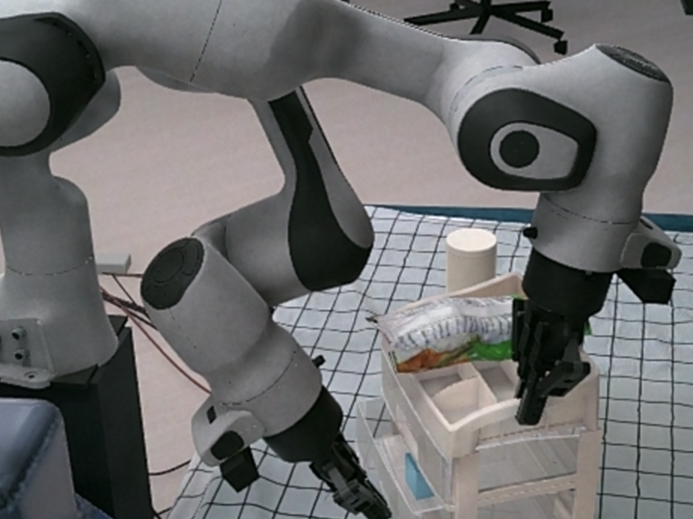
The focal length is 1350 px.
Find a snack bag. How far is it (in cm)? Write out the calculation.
Position in the image: (455, 321)
Edge pixels: (444, 298), (453, 365)
Span in pixels = sqrt((453 - 444)^2 + (365 - 298)^2) = 68 px
Real span: about 6.5 cm
Distance from the camera = focal length * real span / span in pixels = 1350 * 6.5 / 68 = 129.0 cm
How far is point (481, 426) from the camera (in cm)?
123.4
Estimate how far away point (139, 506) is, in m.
1.91
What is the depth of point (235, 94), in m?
1.06
